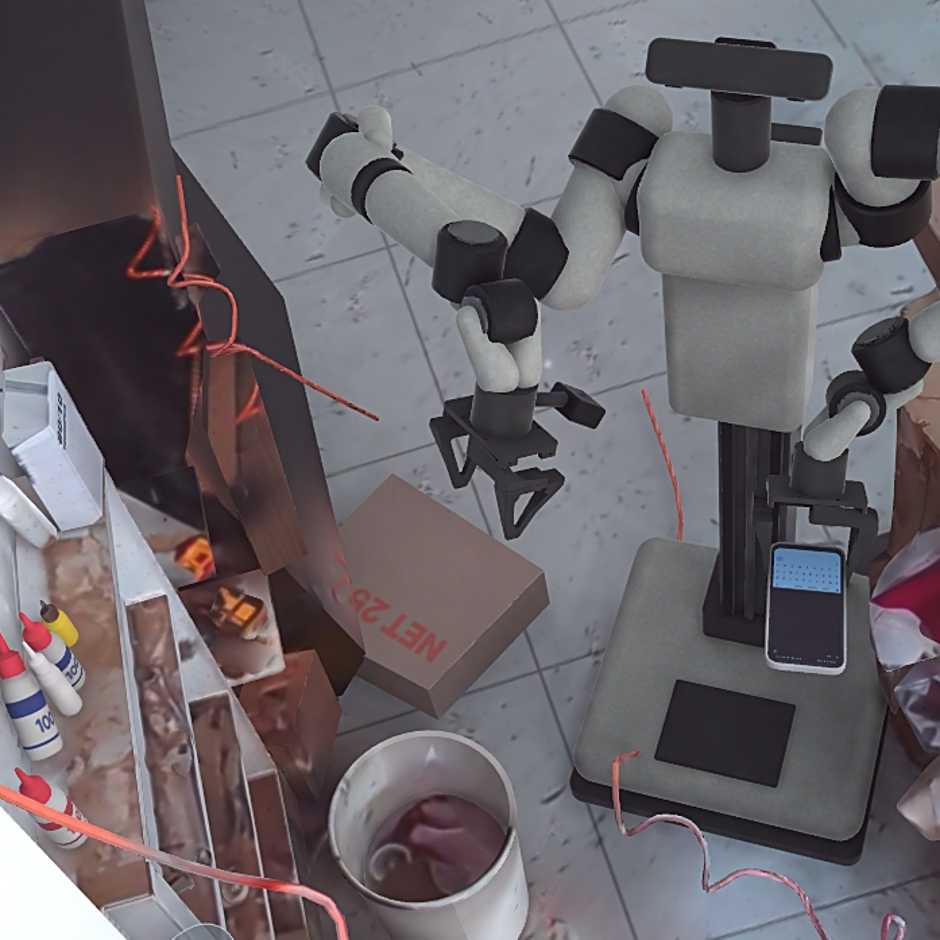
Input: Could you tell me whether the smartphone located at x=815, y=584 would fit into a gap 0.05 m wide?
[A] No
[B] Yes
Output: [A] No
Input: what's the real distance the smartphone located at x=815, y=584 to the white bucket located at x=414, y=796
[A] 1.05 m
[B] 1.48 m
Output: [A] 1.05 m
